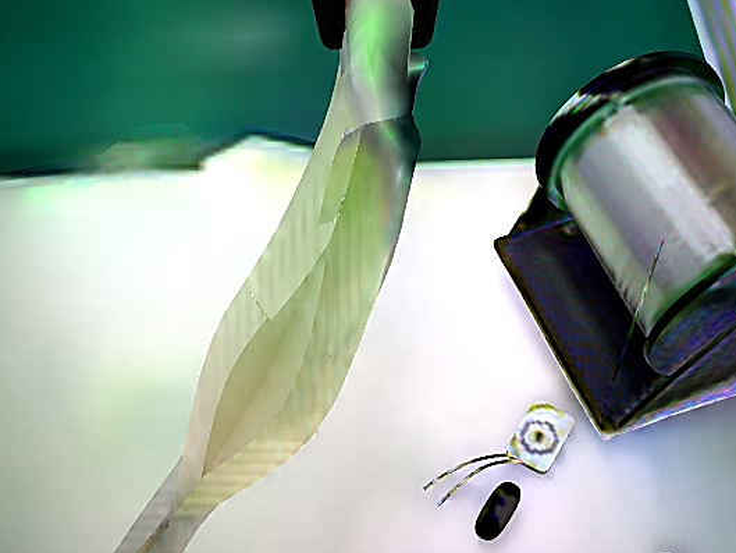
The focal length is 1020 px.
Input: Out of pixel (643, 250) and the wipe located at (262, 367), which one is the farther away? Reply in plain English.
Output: Of the two, pixel (643, 250) and the wipe located at (262, 367), the farther is pixel (643, 250).
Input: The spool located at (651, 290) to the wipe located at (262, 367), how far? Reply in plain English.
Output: As the crow flies, the spool located at (651, 290) to the wipe located at (262, 367) is 18.3 centimeters.
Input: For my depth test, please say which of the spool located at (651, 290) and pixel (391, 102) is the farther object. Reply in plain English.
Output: Of the spool located at (651, 290) and pixel (391, 102), the one with the larger depth is the spool located at (651, 290).
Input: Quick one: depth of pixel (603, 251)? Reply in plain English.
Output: The range from the camera to pixel (603, 251) is 31.6 centimeters.
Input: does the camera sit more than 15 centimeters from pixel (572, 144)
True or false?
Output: true
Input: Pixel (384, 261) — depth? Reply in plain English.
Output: The distance from the camera to pixel (384, 261) is 15.2 centimeters.
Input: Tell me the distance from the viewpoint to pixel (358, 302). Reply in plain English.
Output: Seen from the camera, pixel (358, 302) lies at a depth of 14.4 centimeters.
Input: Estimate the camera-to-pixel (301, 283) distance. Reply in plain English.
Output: The estimated depth of pixel (301, 283) from the camera is 14.0 centimeters.
